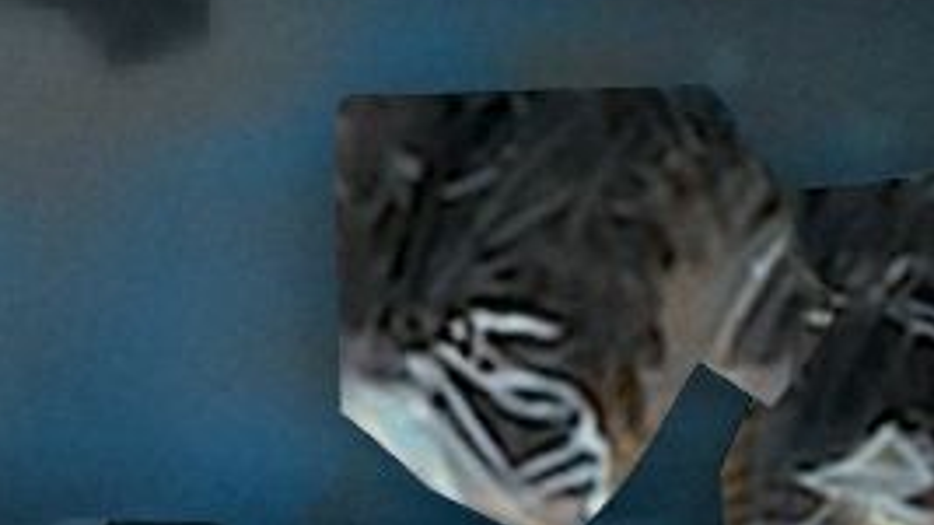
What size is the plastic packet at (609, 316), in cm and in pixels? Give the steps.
Actual span ≈ 7.7 cm
Edges: (339, 324), (831, 310)
Apparent span = √((831 - 339)² + (324 - 310)²) = 492 px
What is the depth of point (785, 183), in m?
0.188
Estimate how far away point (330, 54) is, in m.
0.165
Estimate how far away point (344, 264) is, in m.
0.153
